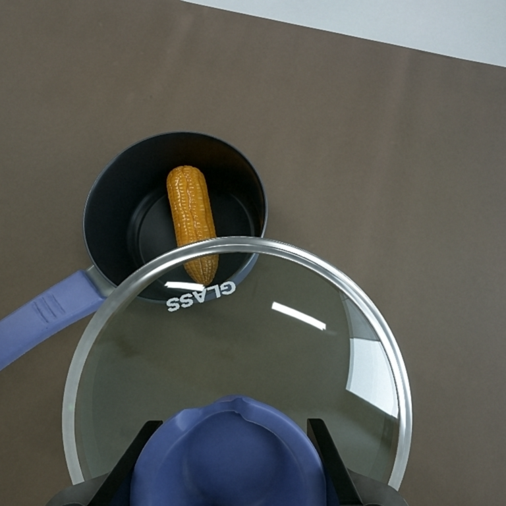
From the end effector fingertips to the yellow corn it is 21 centimetres.
